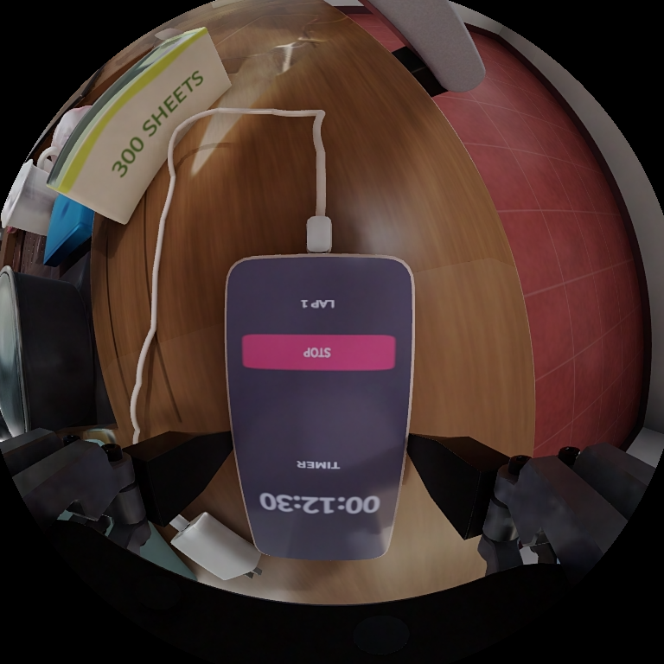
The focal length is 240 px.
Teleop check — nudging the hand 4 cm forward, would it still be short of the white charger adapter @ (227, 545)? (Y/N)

N

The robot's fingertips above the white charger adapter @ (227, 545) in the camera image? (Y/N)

Y.

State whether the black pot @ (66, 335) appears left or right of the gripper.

Confirmed: left.

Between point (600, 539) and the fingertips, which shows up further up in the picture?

The fingertips are further up in the picture.

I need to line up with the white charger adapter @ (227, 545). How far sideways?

Should be 0.067 m left.

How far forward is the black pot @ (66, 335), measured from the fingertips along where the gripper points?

Around 0.006 m forward.

